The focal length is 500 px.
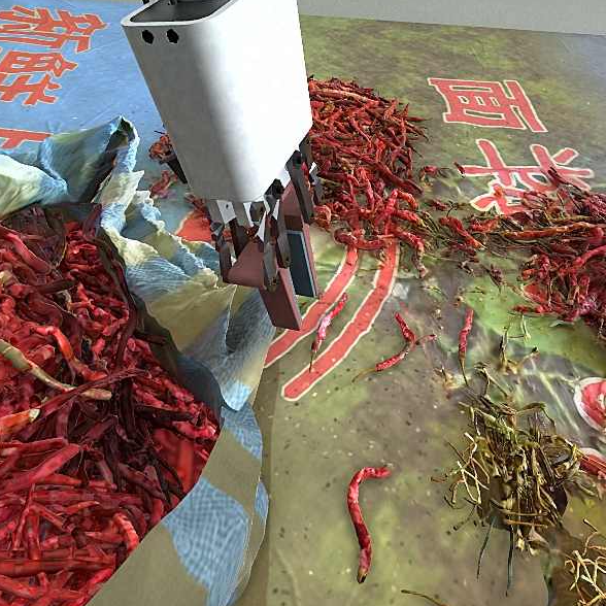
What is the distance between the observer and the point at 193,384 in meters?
0.45

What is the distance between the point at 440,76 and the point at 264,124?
84.7 centimetres

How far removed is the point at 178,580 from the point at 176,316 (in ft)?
0.68

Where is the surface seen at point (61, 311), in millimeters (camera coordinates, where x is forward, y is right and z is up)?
(459, -218, -7)

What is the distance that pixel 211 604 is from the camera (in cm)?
29.4

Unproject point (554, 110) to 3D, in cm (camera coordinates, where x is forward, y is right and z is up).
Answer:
(87.0, 45.9, 35.0)

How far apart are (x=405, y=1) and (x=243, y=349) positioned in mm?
1164

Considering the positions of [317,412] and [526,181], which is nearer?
[317,412]

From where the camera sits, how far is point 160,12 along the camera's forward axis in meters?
0.19

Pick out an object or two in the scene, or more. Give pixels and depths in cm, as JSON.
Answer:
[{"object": "curved red chili", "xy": [380, 473], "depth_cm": 42.7}]

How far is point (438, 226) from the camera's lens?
0.65 metres

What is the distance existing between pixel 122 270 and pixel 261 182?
10.03 inches

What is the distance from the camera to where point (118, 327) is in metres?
0.49

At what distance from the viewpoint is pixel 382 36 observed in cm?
105.0

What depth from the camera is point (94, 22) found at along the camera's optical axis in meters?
1.02

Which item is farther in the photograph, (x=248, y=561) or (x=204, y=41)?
(x=248, y=561)

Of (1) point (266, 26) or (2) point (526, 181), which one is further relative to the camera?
(2) point (526, 181)

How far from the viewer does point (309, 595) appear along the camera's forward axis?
376mm
